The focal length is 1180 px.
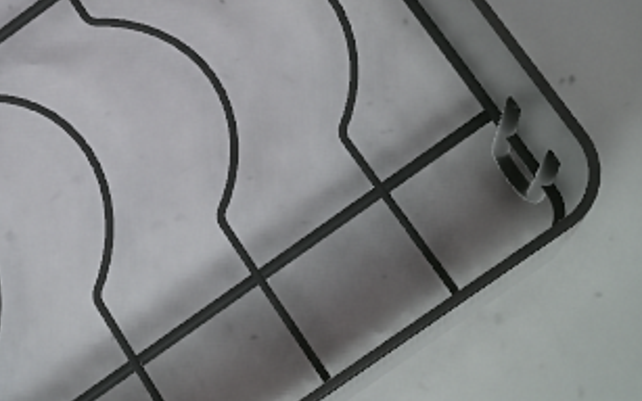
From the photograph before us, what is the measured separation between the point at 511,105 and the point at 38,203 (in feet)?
0.433

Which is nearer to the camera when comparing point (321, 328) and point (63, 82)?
point (321, 328)

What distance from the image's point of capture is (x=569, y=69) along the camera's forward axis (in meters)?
0.303

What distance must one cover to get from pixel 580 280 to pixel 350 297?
56 millimetres

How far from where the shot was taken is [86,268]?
1.011ft

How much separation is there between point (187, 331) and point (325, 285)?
4.2 centimetres

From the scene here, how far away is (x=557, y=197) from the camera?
0.271m

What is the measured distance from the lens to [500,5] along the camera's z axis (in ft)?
1.011

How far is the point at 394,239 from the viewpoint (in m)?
0.300

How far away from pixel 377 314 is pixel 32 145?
104 millimetres

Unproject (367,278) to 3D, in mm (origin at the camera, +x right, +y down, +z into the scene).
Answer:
(11, 20, 299)

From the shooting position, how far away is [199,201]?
1.010ft

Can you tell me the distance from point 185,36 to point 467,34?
0.091 m

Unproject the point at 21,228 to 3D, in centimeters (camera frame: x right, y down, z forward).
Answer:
(-8.0, 0.8, 31.2)

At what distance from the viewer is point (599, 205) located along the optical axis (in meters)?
0.296

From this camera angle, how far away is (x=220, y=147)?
0.310 metres

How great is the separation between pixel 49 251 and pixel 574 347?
0.137 m

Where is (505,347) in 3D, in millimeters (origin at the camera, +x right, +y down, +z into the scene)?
(45, 36, 292)

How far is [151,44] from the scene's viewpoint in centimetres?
31.7
